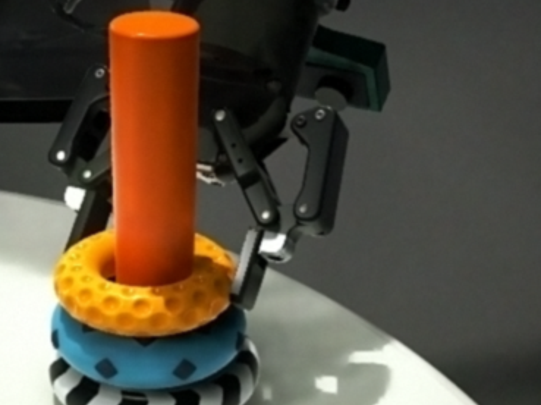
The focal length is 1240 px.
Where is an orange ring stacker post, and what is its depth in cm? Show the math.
Location: (144, 254)
Edges: (111, 149), (196, 149)
Size in the image = 196 − 111 = 85 px
Actual size ≈ 3.9 cm
Depth = focal length × actual size / size in the image = 1240 × 3.9 / 85 = 56.9 cm
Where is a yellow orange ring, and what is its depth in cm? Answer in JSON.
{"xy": [203, 300], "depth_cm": 57.7}
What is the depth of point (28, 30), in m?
1.149
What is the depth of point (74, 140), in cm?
64.0
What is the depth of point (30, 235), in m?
0.790
